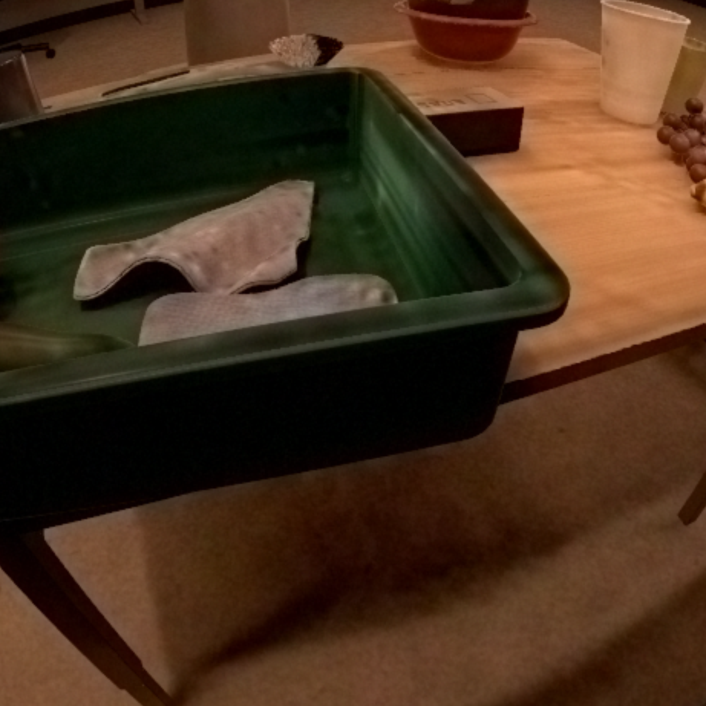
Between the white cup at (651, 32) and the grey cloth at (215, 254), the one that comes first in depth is the grey cloth.
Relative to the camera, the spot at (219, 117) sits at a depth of 0.35 m.
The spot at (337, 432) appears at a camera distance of 0.20 m.
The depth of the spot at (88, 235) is 0.35 m.
